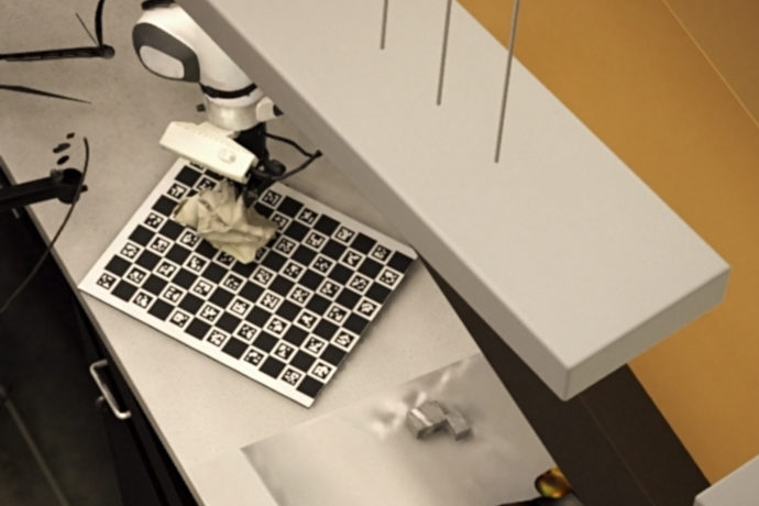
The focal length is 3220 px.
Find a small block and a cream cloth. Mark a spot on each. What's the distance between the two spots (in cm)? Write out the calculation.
Small block: pixel (432, 416), depth ≈ 434.4 cm
Cream cloth: pixel (198, 213), depth ≈ 440.4 cm
Gap across the image ≈ 42.3 cm
Depth gap = 440.4 - 434.4 = 6.0 cm
Straight-line distance = sqrt(gap across the image^2 + depth gap^2) = sqrt(42.3^2 + 6.0^2) = 42.7 cm
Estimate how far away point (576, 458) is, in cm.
359.7
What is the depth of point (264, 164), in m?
4.328
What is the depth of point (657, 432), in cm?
350.2
